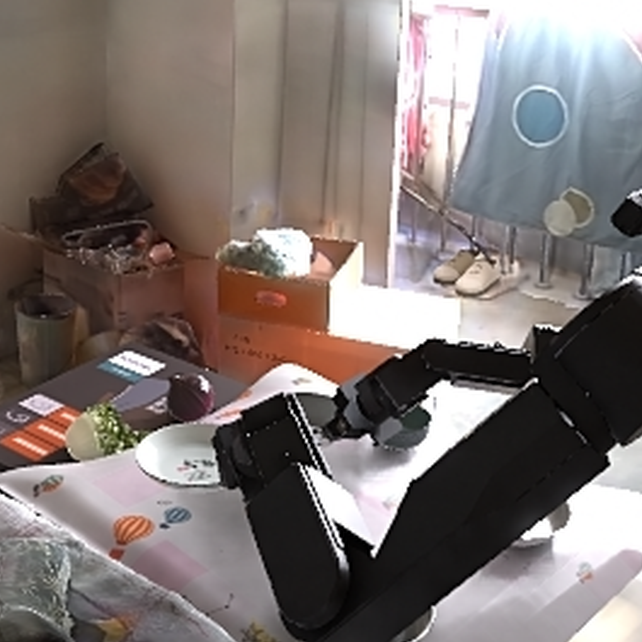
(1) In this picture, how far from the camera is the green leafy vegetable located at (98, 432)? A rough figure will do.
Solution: 1.8 m
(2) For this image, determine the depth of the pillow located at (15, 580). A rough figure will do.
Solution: 1.2 m
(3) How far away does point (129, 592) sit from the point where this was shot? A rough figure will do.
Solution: 1.3 m
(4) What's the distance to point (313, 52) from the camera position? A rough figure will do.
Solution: 2.9 m
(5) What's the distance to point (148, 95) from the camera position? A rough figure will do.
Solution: 3.0 m
